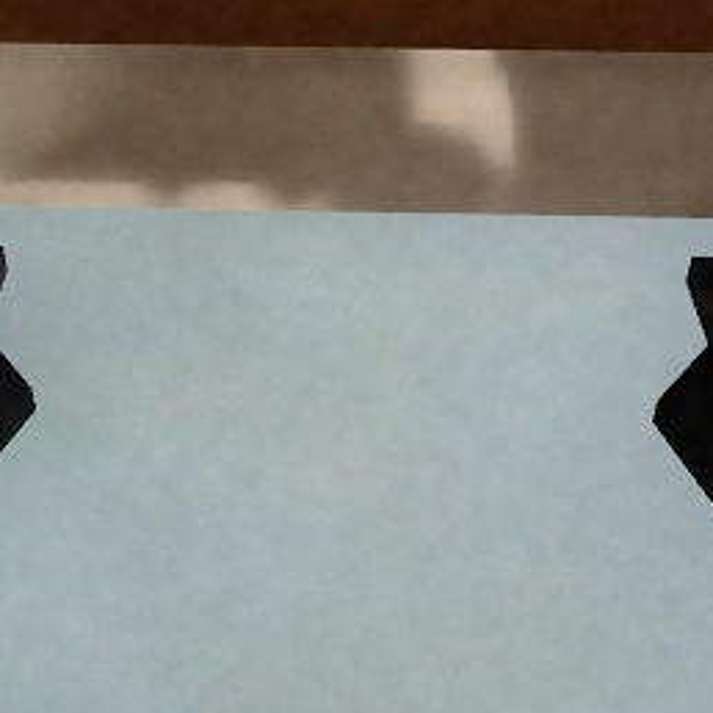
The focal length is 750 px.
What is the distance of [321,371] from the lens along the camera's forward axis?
0.516 feet

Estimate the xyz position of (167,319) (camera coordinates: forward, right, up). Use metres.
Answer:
(0.157, -0.039, 0.007)

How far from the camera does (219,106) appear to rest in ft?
0.29

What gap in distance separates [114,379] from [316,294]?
0.05m

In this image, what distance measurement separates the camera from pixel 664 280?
0.16 m

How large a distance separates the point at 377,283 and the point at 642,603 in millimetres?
89

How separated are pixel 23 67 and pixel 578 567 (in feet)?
0.44

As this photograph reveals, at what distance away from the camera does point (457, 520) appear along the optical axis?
0.16m

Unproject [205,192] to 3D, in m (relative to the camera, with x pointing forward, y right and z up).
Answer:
(0.091, -0.018, 0.019)

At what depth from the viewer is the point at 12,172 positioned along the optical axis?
0.09 m

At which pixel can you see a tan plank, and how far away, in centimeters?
(675, 156), 9.1 centimeters

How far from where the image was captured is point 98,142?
0.296ft

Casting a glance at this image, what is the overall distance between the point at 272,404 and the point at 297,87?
0.08m

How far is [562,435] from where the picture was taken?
0.518 ft

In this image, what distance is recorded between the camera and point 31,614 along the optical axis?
0.16 m
